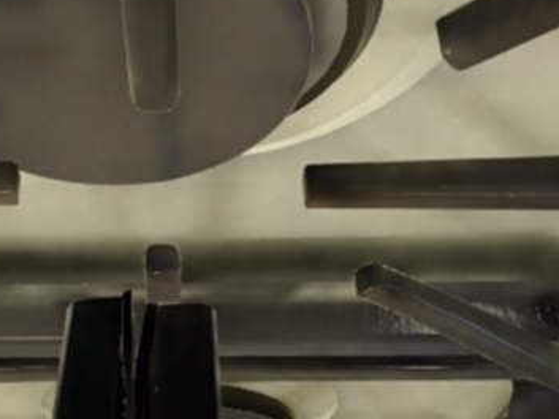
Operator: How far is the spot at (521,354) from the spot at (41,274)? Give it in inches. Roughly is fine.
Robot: about 5 inches
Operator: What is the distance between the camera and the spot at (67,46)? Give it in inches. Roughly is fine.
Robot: about 6 inches
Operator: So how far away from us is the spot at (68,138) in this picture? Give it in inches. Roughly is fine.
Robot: about 7 inches
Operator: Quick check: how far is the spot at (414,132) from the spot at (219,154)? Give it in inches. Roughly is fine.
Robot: about 2 inches
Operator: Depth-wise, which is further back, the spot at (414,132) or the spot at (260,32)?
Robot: the spot at (414,132)
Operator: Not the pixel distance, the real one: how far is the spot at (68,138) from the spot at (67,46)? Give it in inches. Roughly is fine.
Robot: about 1 inch
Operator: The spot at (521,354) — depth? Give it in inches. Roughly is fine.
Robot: about 8 inches
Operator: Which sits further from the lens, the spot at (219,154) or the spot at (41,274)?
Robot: the spot at (41,274)
